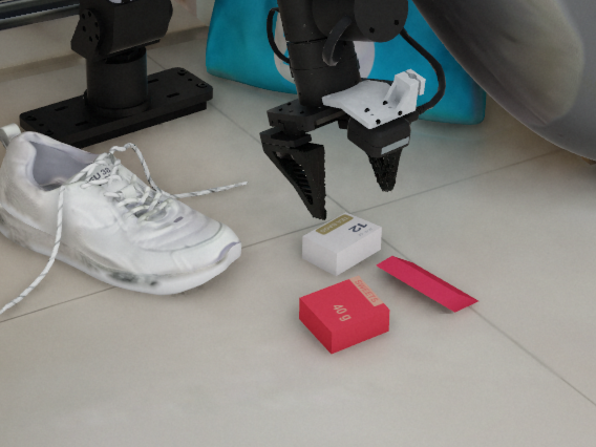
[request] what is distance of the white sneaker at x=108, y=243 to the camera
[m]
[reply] 1.6
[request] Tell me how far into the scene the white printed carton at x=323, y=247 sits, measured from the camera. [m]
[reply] 1.7
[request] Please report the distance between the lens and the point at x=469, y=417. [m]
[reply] 1.5
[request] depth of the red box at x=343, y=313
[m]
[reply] 1.6
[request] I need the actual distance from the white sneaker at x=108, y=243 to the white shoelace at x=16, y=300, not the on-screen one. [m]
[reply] 0.1
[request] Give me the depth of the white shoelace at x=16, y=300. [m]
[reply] 1.6
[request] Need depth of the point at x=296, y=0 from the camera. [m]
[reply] 1.6
